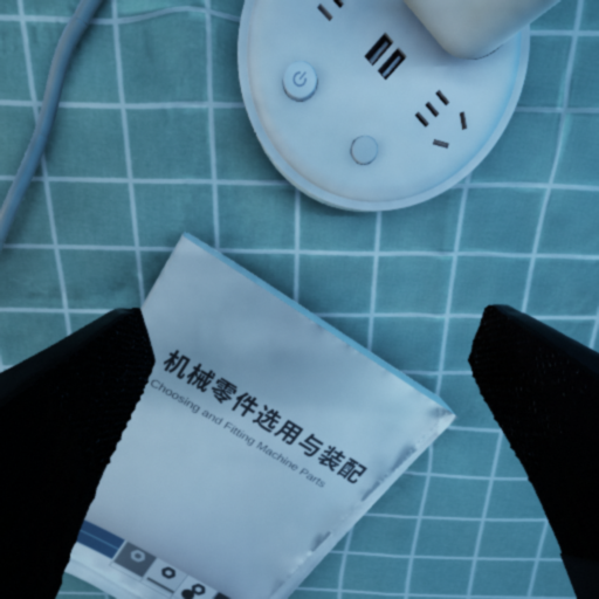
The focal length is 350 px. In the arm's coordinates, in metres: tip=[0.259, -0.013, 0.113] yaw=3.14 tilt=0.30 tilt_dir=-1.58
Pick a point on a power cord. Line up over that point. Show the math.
Power cord: at (78, 28)
Where the gripper would land: (305, 270)
Gap right in the picture ~ -0.113 m
Gap up in the picture ~ 0.124 m
Picture right, in the arm's axes = (cos(yaw), sin(yaw)) = (cos(3.14), sin(3.14)) = (-1.000, 0.002)
Picture up, in the arm's axes = (-sin(yaw), cos(yaw)) = (-0.002, -1.000)
Move = gap right * picture right + gap up * picture up = -0.113 * (-1.000, 0.002) + 0.124 * (-0.002, -1.000) = (0.113, -0.124) m
Target = tip + move = (0.259, -0.013) + (0.113, -0.124) = (0.372, -0.137) m
Length of the move = sqrt(0.113**2 + (-0.124)**2) = 0.168 m
Lined up before the move (within 0.02 m)? 0.168 >= 0.02, so no
